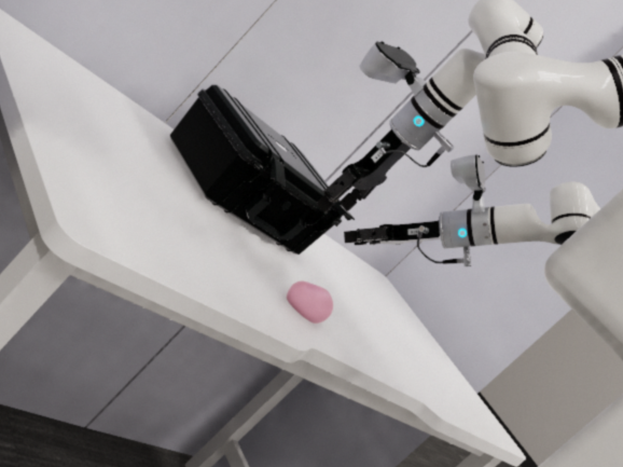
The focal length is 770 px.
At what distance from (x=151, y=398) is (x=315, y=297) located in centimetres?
92.0

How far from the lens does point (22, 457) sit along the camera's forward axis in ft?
5.282

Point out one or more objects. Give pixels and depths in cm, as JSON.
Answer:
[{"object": "black box", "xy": [282, 210], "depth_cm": 130.0}, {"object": "pink peach", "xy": [318, 304], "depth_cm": 113.4}]

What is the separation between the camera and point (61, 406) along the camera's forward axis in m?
1.774

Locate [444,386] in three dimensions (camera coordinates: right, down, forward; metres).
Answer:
(0.263, 0.302, 1.519)

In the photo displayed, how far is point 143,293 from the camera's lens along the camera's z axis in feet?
2.719

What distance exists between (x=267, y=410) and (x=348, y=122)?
81.8cm

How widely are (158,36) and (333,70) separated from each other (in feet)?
1.215

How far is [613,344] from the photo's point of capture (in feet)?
2.777

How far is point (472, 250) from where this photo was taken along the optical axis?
189.8 cm

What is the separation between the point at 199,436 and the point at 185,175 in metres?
1.063

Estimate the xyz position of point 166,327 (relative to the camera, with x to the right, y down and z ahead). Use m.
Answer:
(-0.334, 0.216, 1.766)

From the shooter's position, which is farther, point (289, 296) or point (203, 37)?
point (203, 37)

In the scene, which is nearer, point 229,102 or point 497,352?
point 229,102

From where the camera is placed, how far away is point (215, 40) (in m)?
1.376

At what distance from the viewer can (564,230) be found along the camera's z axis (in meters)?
1.098

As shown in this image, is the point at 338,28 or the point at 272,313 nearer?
the point at 272,313

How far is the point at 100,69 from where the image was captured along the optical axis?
4.311 feet
